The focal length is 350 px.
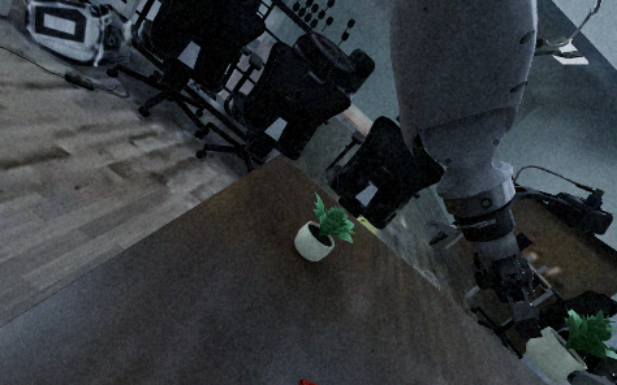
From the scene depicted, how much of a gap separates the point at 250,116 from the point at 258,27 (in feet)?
1.555

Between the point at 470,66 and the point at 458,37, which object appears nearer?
the point at 458,37

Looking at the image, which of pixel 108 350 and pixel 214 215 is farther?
pixel 214 215

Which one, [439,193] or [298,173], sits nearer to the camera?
[439,193]

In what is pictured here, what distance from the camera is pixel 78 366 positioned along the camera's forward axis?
0.810 feet

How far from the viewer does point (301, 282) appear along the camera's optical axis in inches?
20.13

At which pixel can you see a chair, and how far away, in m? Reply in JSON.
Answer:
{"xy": [227, 4], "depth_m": 1.877}

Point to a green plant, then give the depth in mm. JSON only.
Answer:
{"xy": [555, 363], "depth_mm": 401}

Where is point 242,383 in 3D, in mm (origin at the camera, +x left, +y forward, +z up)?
(61, 318, -179)

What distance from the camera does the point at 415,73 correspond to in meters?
0.266

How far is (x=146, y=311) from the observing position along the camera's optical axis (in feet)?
1.031

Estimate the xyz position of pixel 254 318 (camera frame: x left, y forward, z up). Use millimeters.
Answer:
(61, 394, -145)

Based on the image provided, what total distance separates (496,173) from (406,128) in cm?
10.5

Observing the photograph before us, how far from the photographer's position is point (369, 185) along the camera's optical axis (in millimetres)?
2072

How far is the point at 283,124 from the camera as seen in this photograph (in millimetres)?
2029

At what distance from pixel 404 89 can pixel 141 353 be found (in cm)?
30.2

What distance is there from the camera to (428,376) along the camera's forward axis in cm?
54.2

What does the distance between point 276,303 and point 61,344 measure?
9.20 inches

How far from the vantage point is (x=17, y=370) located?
224mm
